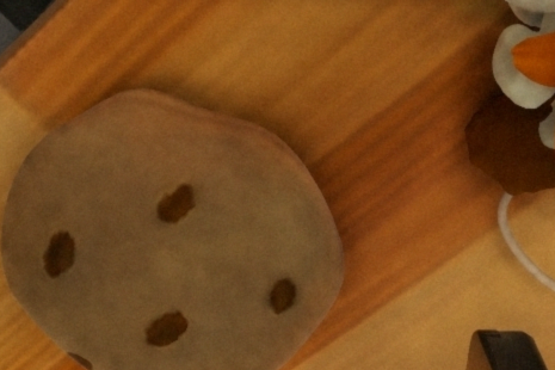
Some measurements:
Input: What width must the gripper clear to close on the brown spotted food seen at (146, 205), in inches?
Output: It measures about 1.9 inches.
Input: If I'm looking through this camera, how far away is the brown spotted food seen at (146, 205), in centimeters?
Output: 13.7 centimeters from the camera.
